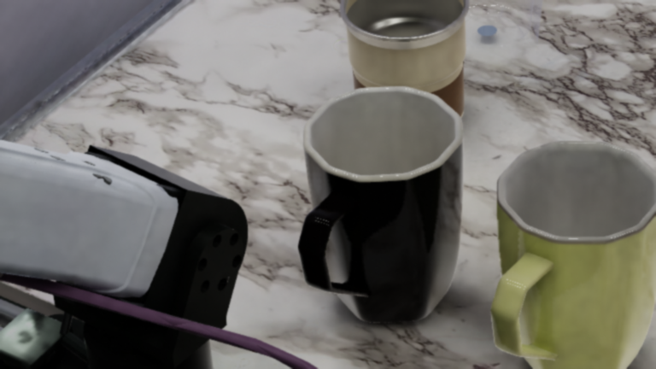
is the black cup at pixel <362, 172> behind the spot at pixel <53, 169> depth-wise
Yes.
Estimate how far from the lens the spot at pixel <597, 316> is. [metres]
1.029 metres.
Please tell me the depth of the spot at pixel <496, 77> as seen from the camera. [metres]
1.314 metres.
Does the spot at pixel <407, 96> fall at a range of less than 2 metres from the camera?
Yes.
Say whether the spot at pixel <492, 309> is located less than 0.4 metres from the camera that shot this.
No.
depth from camera for the spot at pixel <281, 90>
[metres]
1.318 metres.
Could you estimate how far the spot at pixel <535, 266> is from the camera in metres?
1.004 metres.
